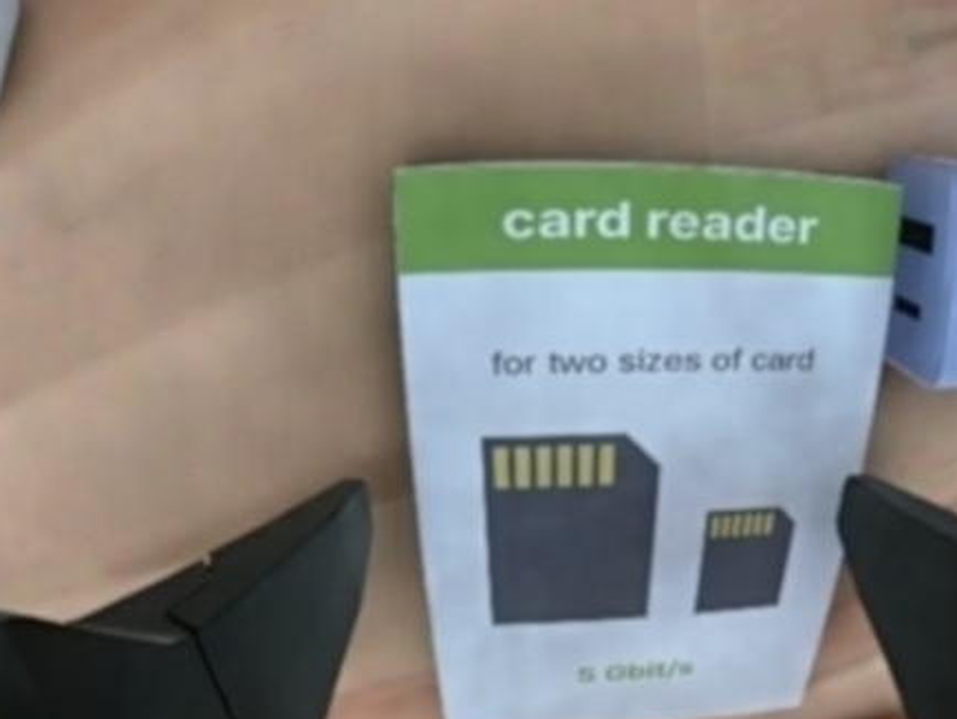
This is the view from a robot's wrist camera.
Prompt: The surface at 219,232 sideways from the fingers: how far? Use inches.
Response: Around 2.6 inches left.

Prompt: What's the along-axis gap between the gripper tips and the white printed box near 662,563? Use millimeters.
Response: Approximately 6 millimeters.

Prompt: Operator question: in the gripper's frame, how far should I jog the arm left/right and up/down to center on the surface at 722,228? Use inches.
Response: It's 0.7 inches right and 1.8 inches up.

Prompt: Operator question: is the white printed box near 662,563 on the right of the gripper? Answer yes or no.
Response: yes

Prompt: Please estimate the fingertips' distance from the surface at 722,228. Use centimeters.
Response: Around 4.9 centimeters to the surface at 722,228.

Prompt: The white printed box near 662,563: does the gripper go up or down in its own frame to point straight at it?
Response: Go down.

